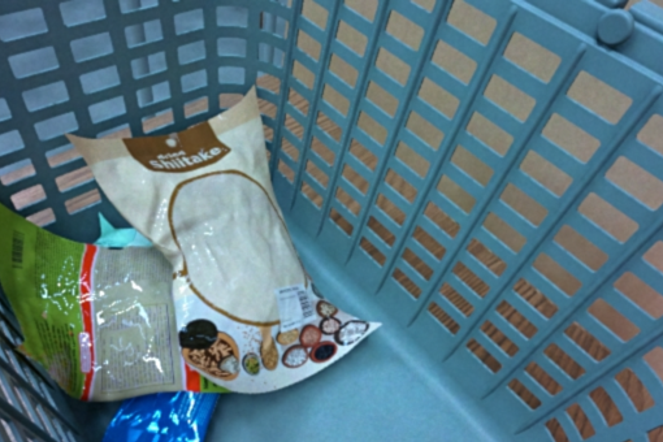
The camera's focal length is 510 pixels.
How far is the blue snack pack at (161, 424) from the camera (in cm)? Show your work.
Real size ≈ 6.0 cm
Endpoints: (113, 419), (206, 430)
Apparent size = √((206 − 113)² + (430 − 419)²) = 94 px
Depth = focal length × real size / apparent size = 510 × 6.0 / 94 = 32.6 cm
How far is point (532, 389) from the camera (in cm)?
32.6
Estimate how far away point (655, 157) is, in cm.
22.2
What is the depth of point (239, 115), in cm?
40.8
